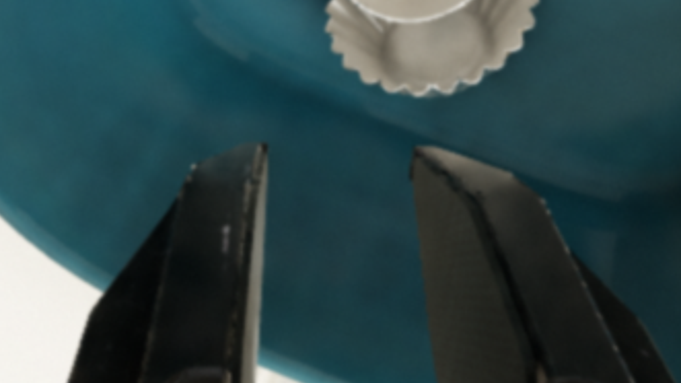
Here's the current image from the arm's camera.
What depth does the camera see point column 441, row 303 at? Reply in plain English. About 9.1 cm from the camera.
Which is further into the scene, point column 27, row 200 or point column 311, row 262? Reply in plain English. Point column 311, row 262 is further away.
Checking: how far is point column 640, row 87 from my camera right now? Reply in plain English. Around 21.2 cm.
